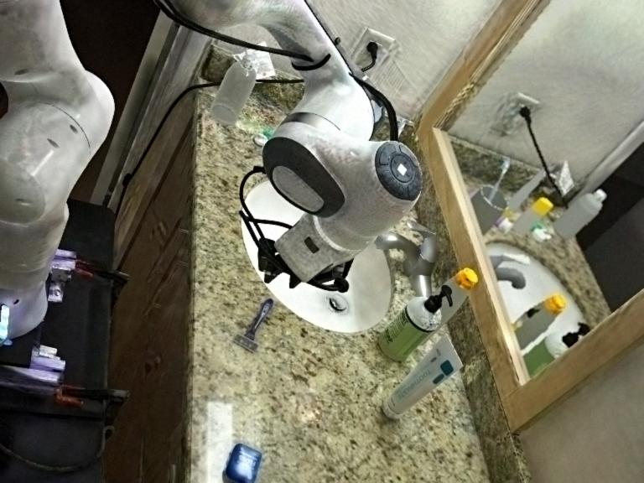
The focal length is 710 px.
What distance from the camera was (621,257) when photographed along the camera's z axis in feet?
3.690

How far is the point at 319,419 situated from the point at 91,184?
1.658 meters

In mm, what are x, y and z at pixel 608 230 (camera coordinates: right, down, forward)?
(468, -19, 1164)

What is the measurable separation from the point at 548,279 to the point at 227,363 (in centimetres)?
57.8

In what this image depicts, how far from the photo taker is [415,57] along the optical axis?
5.516ft

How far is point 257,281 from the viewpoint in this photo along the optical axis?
4.250 feet

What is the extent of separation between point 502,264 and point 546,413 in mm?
312

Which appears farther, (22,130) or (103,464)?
(103,464)

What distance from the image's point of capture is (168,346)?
53.79 inches

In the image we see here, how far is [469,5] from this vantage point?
159.6 centimetres

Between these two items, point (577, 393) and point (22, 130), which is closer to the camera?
point (22, 130)

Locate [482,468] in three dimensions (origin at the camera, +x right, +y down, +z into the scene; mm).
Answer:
(283, 400, 1255)

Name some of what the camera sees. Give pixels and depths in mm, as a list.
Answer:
- green soap bottle (402, 333): 1283 mm
- white tube (419, 376): 1166 mm
- clear bottle (232, 87): 1493 mm
- small blue container (251, 459): 1028 mm
- tap (422, 262): 1485 mm
- purple razor (247, 338): 1181 mm

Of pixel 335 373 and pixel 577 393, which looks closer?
pixel 577 393

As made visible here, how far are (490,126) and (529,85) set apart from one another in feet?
0.415

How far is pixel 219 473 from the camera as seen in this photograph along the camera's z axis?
1010 millimetres

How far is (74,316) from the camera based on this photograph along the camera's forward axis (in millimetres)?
1184

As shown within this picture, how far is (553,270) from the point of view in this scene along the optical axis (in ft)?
4.115
